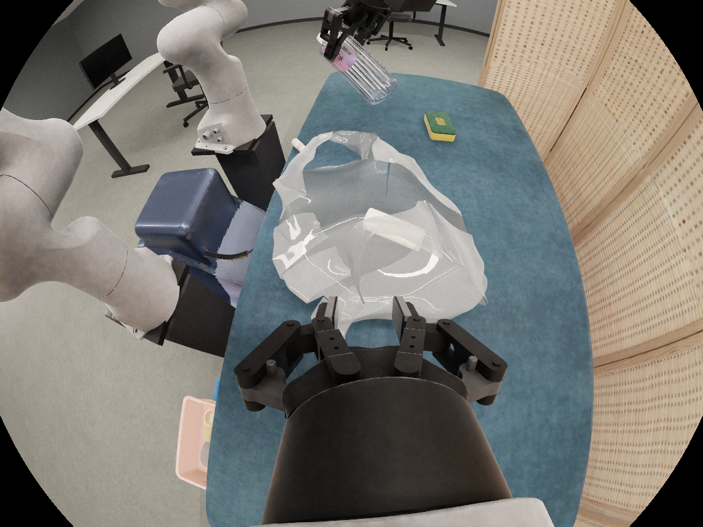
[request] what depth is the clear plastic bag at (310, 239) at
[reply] 0.37 meters.
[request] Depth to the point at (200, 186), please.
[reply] 0.53 meters.
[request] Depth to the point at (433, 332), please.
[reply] 0.15 meters.
